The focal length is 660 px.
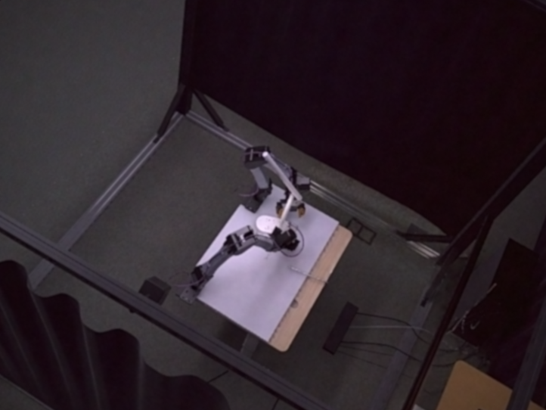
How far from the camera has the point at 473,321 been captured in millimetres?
3806

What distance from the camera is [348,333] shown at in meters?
3.917

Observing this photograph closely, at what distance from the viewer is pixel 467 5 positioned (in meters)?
2.914

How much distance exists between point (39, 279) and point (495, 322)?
8.515 feet

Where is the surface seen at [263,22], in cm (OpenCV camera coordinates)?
(-5.1, -99.1, 355.9)

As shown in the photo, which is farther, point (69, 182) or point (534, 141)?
point (69, 182)

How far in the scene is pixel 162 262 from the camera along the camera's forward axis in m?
3.931

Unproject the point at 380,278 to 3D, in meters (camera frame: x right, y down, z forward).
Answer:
(0.682, 0.466, 4.149)

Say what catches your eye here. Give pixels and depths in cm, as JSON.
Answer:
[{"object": "white desk lamp", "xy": [264, 225], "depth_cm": 341.5}]

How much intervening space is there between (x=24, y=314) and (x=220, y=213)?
221.0 centimetres

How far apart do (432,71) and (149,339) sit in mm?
2096

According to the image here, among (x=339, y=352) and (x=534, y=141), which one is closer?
(x=534, y=141)

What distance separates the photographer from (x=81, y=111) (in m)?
4.387

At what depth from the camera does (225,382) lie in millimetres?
3632

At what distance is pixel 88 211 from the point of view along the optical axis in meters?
3.994

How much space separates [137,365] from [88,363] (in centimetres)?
35.0

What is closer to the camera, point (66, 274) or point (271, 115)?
point (66, 274)

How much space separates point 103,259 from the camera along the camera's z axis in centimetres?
387.2
